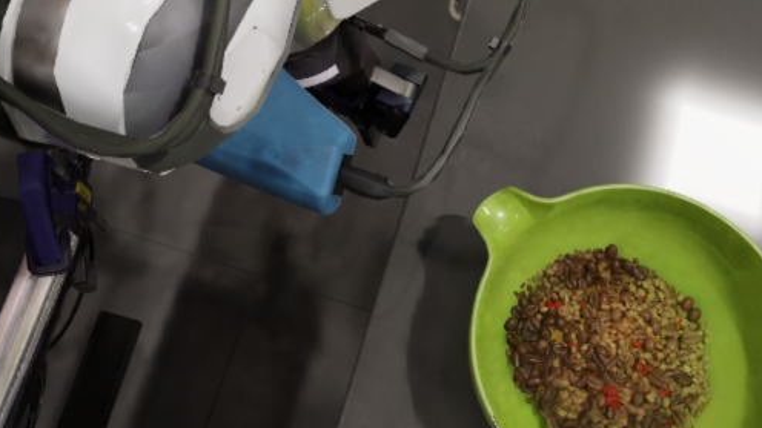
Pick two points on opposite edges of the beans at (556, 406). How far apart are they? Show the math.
Real span: about 2.9 cm
Endpoints: (541, 417), (580, 390)
Span in pixels = sqrt((580 - 541)^2 + (417 - 390)^2) = 47 px
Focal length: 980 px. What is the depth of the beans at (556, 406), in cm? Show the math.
Distance from the camera = focal length * real span / span in pixels = 980 * 2.9 / 47 = 60.5 cm
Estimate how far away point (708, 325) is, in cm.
61.7
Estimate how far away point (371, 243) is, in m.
1.57
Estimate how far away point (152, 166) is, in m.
0.37
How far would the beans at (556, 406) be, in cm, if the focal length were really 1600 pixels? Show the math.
Distance from the camera = focal length * real span / span in pixels = 1600 * 2.9 / 47 = 98.7 cm
